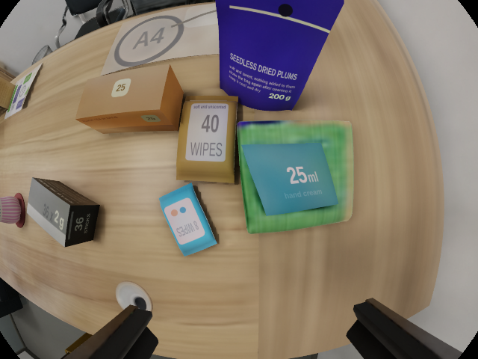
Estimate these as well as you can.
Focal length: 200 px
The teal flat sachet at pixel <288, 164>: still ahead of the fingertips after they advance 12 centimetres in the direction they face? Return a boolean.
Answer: true
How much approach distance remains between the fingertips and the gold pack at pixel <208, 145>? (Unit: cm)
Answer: about 15.8 centimetres
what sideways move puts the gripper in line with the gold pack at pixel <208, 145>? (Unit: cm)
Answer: left 4.8 centimetres
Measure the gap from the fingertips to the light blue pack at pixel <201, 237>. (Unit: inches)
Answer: about 6.9 inches
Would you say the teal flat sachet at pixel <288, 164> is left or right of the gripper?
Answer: right
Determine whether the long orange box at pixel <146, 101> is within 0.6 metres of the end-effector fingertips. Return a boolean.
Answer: true
